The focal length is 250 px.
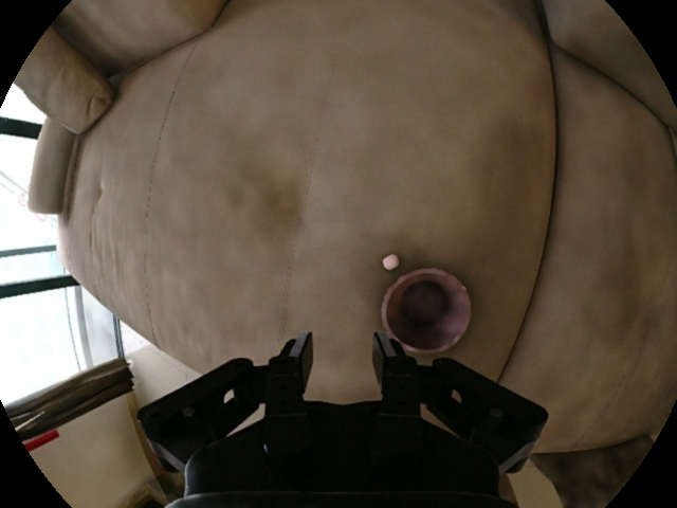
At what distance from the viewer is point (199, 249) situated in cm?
31.2

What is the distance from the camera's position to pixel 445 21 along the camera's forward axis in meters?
0.212

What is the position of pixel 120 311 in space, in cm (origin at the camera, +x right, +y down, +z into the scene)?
(-48.2, 12.7, 40.3)

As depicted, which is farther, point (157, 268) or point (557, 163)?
point (157, 268)

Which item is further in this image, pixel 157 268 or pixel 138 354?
pixel 138 354

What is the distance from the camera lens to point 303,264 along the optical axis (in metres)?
0.286

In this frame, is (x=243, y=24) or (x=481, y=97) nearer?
(x=481, y=97)

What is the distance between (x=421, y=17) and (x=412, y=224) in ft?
0.944

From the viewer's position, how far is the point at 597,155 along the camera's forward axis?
0.616 ft

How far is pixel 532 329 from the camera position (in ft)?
0.819

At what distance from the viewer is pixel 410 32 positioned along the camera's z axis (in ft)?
0.735

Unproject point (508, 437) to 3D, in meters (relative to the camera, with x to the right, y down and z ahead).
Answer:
(0.054, 0.058, 0.053)

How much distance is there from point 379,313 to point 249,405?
0.618 ft

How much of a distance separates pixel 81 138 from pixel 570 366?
3.873ft

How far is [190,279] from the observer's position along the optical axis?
0.320 meters

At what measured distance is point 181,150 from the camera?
0.308m

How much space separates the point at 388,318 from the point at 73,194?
851 mm
